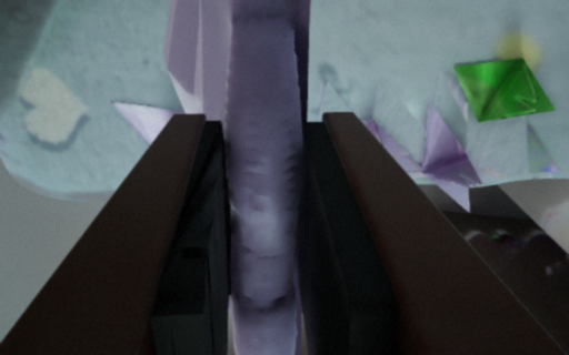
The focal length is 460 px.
Q1. Report the depth value at the surface at (156,46).
1. 194 mm 2. 93 mm 3. 404 mm 4. 843 mm
A1. 3

Q2. Report the depth value at the surface at (380,98).
1. 1888 mm 2. 438 mm 3. 3920 mm 4. 909 mm
A2. 2

Q3. Report the depth value at the surface at (562,41).
1. 424 mm 2. 200 mm
A3. 1

Q4. Report the depth value at the surface at (50,201).
1. 1855 mm 2. 1011 mm 3. 3403 mm
A4. 2

